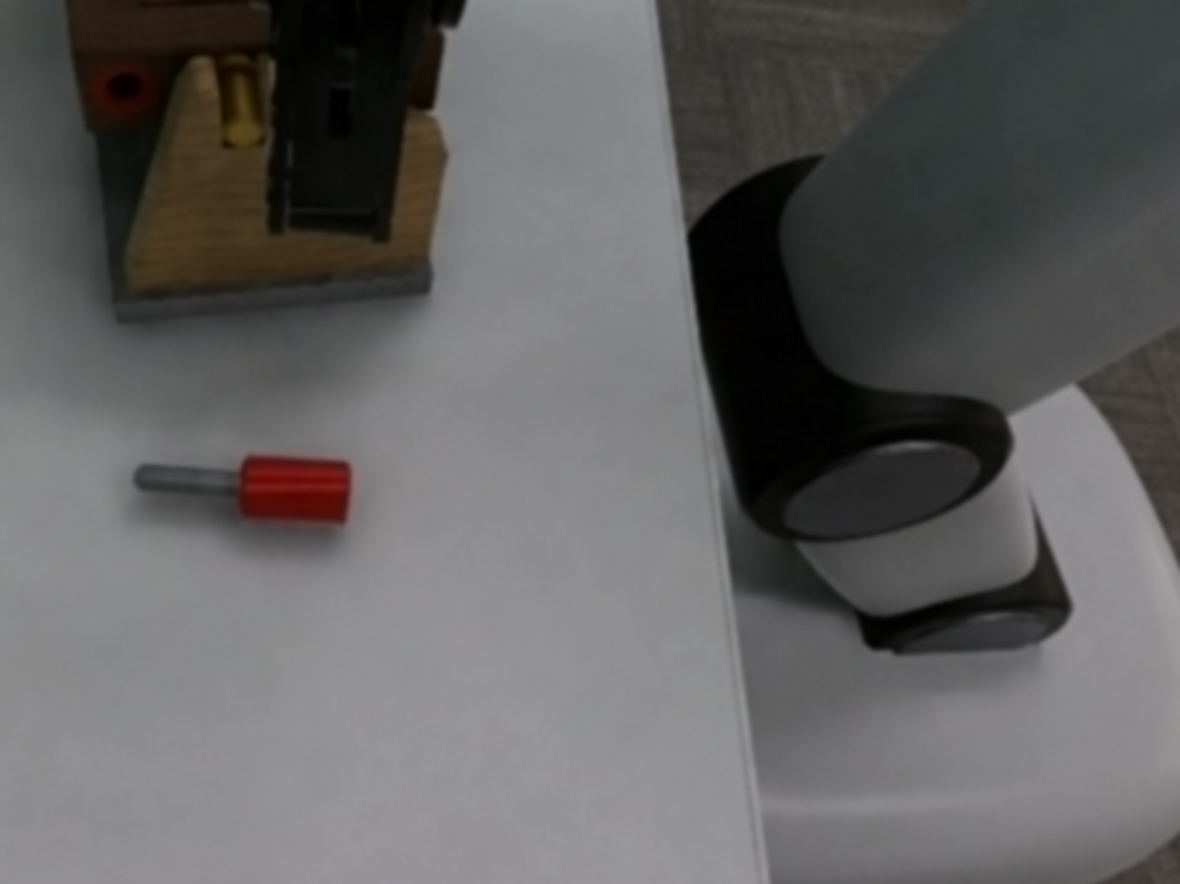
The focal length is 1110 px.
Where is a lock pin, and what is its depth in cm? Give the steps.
Position in the image: (272, 498)
Edges: (133, 476), (351, 494)
Size in pixels = sqrt((351 - 133)^2 + (494 - 476)^2) = 219 px
Actual size ≈ 5.5 cm
Distance from the camera = focal length * actual size / size in pixels = 1110 * 5.5 / 219 = 27.9 cm
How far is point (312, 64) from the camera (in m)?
0.14
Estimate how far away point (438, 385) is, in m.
0.32
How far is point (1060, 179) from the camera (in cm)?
44.0
